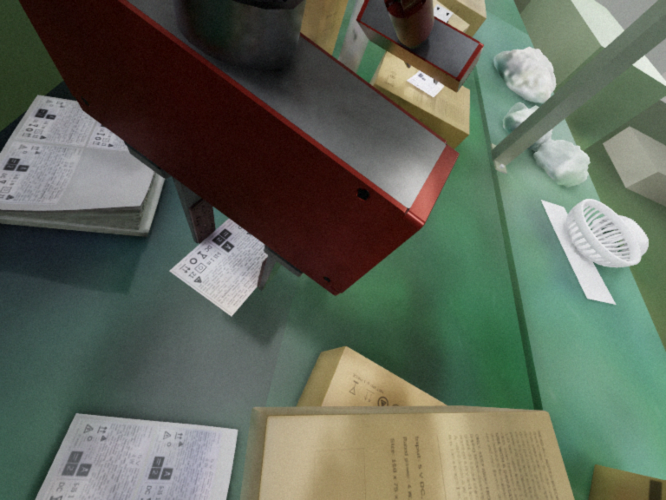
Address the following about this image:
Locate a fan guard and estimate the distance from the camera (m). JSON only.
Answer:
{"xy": [590, 241], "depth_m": 0.566}

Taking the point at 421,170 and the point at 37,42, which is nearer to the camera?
the point at 421,170

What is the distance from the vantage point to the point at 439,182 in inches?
3.29

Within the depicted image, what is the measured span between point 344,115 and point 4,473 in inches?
14.95

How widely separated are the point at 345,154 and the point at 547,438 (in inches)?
9.78

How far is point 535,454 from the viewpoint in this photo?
0.181 meters

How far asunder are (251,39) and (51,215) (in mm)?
350

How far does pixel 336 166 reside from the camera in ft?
0.243

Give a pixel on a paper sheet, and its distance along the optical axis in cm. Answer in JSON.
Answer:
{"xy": [584, 277], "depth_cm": 58.1}

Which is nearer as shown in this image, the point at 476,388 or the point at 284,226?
the point at 284,226

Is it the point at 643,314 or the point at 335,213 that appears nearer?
the point at 335,213

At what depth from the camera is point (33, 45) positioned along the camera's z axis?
4.140 ft

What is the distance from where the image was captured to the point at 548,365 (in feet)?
1.466

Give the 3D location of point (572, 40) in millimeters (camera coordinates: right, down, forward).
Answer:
(1081, -944, 1186)

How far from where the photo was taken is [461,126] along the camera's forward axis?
0.522m

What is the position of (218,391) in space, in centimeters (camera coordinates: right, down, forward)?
(-12.5, 15.4, 28.6)

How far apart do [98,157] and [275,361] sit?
12.65 inches

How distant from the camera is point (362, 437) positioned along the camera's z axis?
0.152 meters

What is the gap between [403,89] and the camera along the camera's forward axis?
51.2 cm
